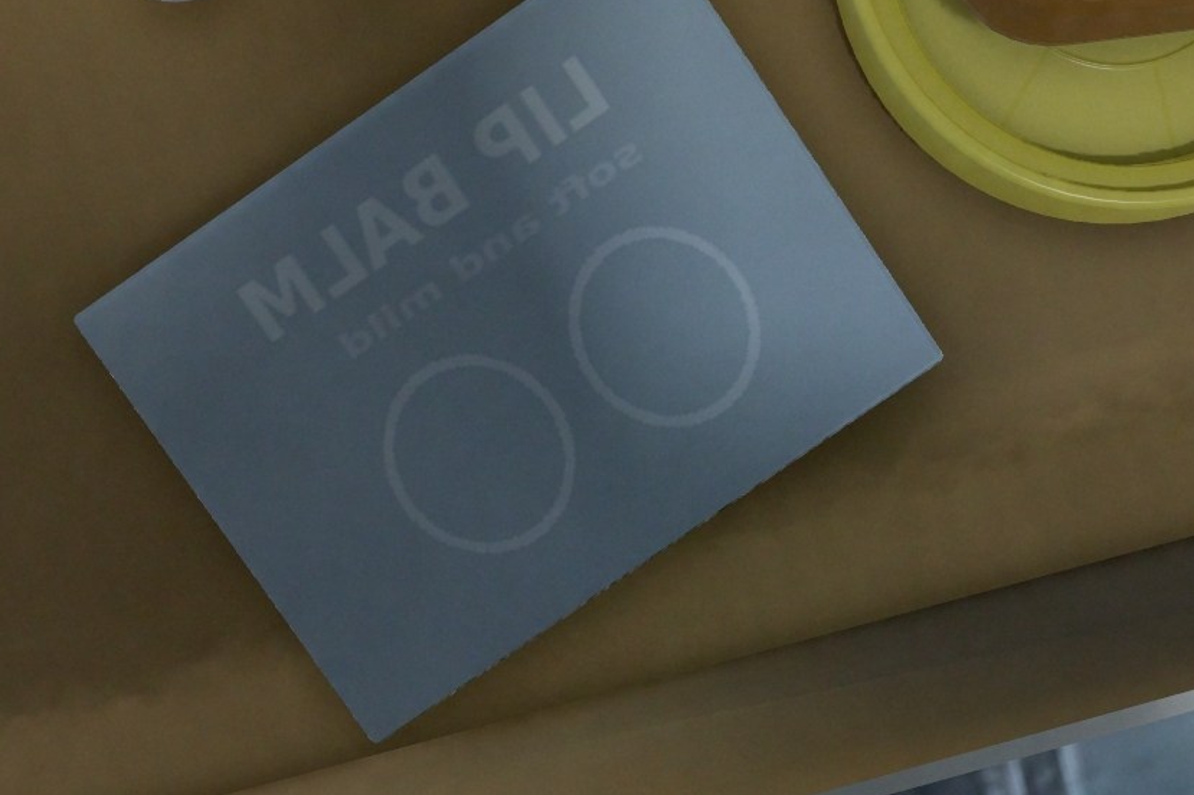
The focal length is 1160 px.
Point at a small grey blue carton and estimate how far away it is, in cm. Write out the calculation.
Location: (455, 379)
Edges: (220, 529), (799, 135)
Apparent size = √((799 − 220)² + (529 − 135)²) = 700 px
True size ≈ 6.3 cm
Depth = focal length × true size / apparent size = 1160 × 6.3 / 700 = 10.4 cm
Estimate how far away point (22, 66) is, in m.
0.122
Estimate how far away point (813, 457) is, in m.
0.126
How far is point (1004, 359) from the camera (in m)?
0.126
